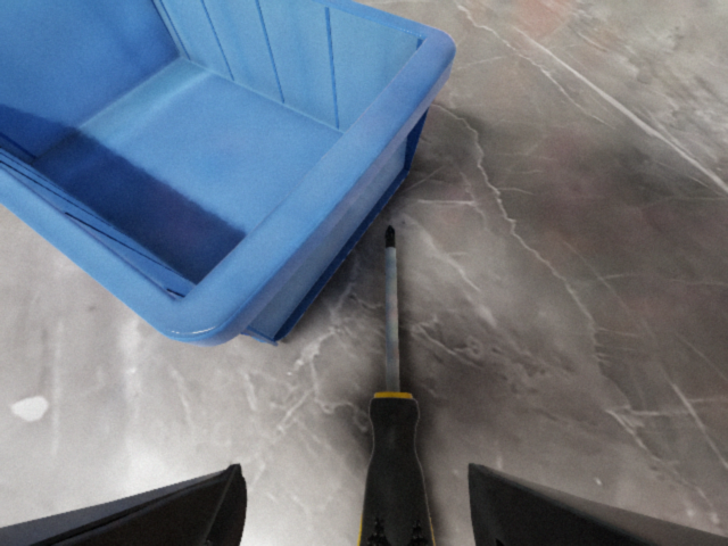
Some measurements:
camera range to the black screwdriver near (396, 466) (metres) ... 0.08
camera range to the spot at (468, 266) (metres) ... 0.13
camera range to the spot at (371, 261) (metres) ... 0.13
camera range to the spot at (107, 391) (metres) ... 0.11
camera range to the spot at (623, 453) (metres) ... 0.10
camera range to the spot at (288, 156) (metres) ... 0.15
